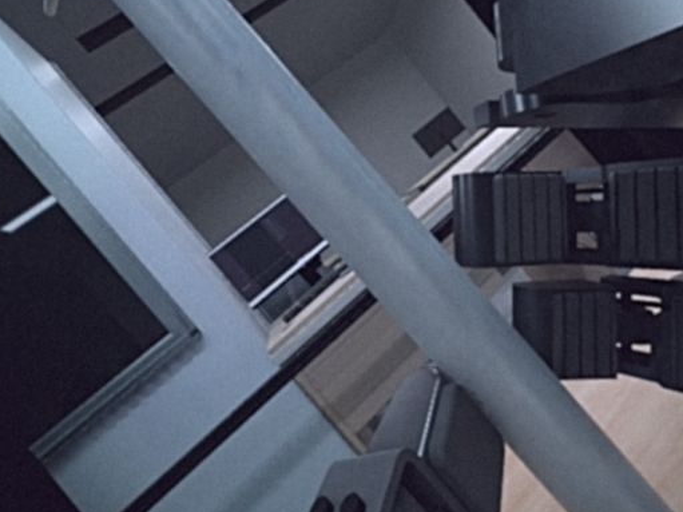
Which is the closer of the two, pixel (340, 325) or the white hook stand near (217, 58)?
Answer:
white hook stand near (217, 58)
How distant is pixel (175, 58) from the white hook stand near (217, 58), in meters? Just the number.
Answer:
0.010
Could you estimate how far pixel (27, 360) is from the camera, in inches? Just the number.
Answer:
50.6
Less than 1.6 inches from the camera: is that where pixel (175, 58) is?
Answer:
No.
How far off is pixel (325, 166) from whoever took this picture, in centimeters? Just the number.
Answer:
8.1
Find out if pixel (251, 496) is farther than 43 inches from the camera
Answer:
Yes.
